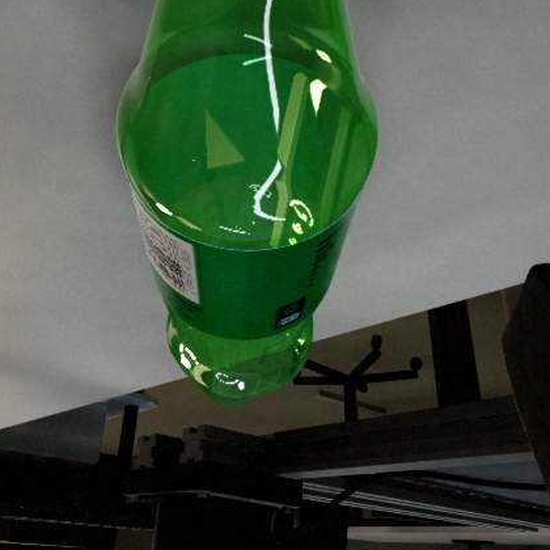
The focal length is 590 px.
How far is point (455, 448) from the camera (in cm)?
38.9
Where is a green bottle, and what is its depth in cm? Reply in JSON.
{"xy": [256, 63], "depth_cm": 10.3}
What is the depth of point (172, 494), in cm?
47.3
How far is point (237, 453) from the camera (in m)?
0.490
